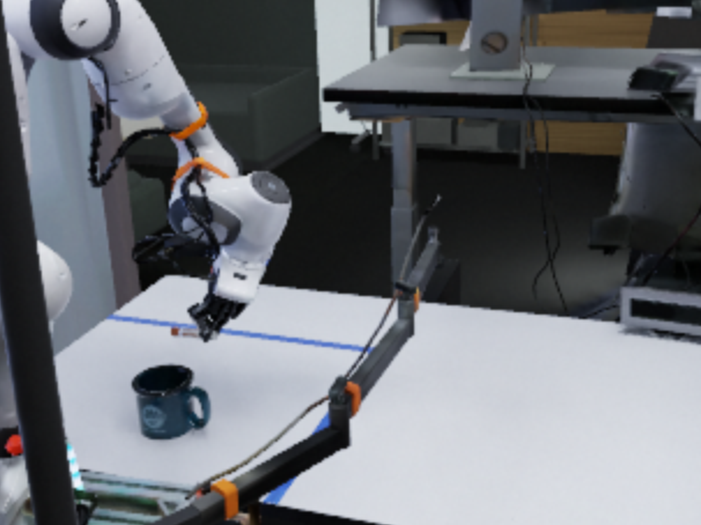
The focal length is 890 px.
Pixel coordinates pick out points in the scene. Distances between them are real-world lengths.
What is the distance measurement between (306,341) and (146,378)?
0.390 meters

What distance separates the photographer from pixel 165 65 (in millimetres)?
1212

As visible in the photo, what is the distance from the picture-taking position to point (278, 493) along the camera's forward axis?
137.6 cm

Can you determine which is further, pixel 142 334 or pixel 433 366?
pixel 142 334

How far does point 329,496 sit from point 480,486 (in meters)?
0.228

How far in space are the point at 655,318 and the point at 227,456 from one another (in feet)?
2.918

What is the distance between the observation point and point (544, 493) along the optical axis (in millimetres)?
1348

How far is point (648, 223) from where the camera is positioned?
2625 mm

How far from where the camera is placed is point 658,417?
1529 mm

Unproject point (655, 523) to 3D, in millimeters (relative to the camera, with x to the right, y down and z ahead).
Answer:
(434, 370, 1274)

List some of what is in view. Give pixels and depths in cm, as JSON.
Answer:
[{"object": "dark teal mug", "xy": [160, 419], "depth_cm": 150.7}]

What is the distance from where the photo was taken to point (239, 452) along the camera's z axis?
1485 millimetres

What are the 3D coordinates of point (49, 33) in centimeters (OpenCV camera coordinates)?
(-34.6, -26.4, 102.6)

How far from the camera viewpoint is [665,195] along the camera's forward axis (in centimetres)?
261.4

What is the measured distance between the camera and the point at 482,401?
5.254 feet

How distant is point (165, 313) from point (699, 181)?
1.591m
